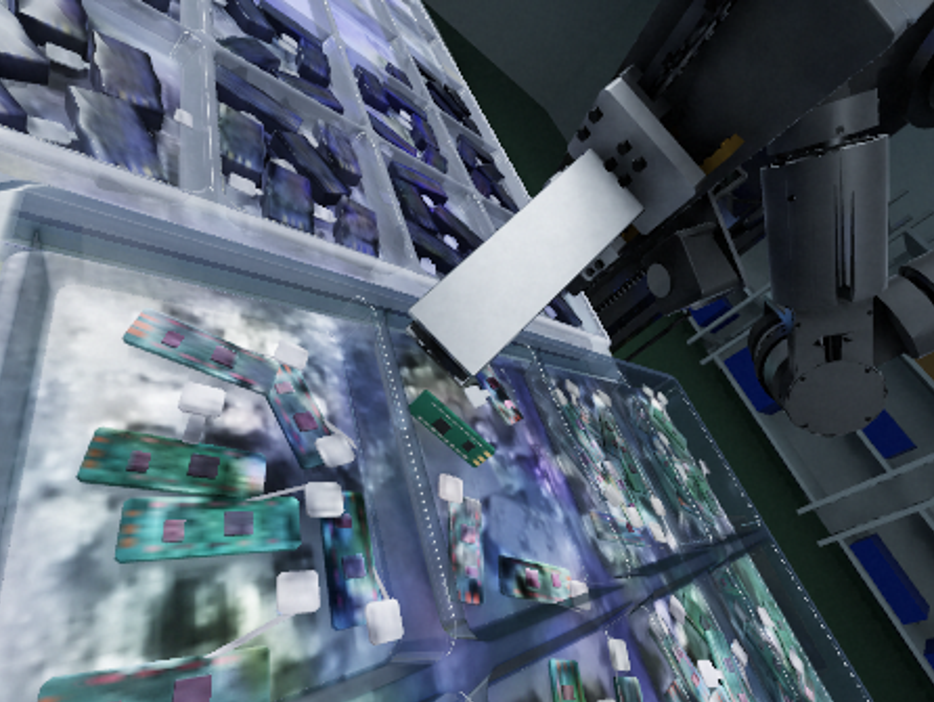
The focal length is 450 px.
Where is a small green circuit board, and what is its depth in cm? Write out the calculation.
Pixel: (449, 434)
Endpoints: (414, 398), (485, 459)
Size in the image = sqrt((485 - 414)**2 + (459 - 398)**2) = 94 px
Physical size ~ 2.8 cm
Depth = focal length * physical size / size in the image = 450 * 2.8 / 94 = 13.4 cm
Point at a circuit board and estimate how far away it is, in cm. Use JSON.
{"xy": [545, 585], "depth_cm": 13.1}
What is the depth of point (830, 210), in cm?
26.7
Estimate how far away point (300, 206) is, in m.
0.159
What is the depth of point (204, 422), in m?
0.092
